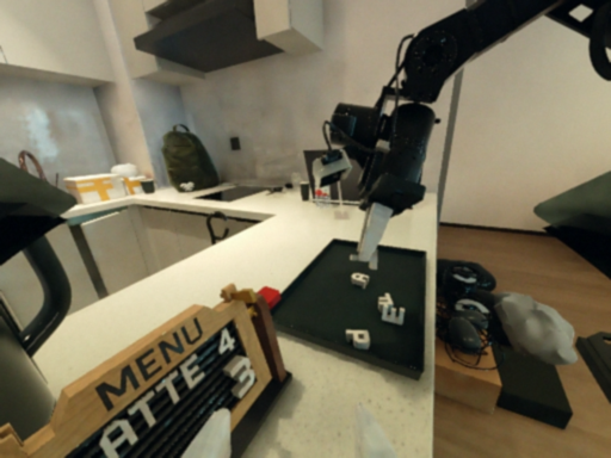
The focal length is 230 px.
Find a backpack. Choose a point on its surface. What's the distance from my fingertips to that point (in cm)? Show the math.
Where the fingertips would meet: at (292, 423), depth ≈ 8.8 cm
Backpack: at (197, 174), depth ≈ 158.9 cm
Ahead = object depth - fingertip depth = 158.9 - 8.8 = 150.1 cm
Right of the fingertips ≈ -73.6 cm
Down from the fingertips ≈ -44.7 cm
Total distance = sqrt(ahead^2 + right^2 + down^2) = sqrt(150.1^2 + (-73.6)^2 + (-44.7)^2) = 173.0 cm
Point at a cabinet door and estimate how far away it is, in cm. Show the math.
Location: (109, 252)
Edge pixels: (94, 260), (138, 242)
Apparent span = sqrt((138 - 94)^2 + (260 - 242)^2) = 48 px
Real span ≈ 28.0 cm
Distance = focal length * real span / apparent span = 230 * 28.0 / 48 = 134.2 cm
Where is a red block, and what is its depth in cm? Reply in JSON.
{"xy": [266, 292], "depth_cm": 27.7}
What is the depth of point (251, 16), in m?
1.003
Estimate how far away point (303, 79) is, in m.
1.339
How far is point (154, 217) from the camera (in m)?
1.510
